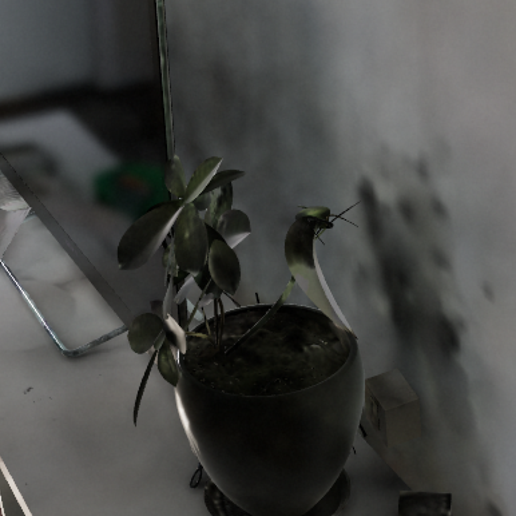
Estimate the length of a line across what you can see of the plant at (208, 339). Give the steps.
Physical size ≈ 26.5 cm
Edges: (129, 345), (351, 329)
Apparent size = √((351 − 129)² + (345 − 329)²) = 223 px
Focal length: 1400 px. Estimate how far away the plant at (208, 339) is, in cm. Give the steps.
Distance from the camera = focal length × physical size / apparent size = 1400 × 26.5 / 223 = 166.4 cm
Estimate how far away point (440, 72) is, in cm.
156.4
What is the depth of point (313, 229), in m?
1.645
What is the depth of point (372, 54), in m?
1.691
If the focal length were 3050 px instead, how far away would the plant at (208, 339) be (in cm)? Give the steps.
Distance from the camera = focal length × physical size / apparent size = 3050 × 26.5 / 223 = 362.4 cm
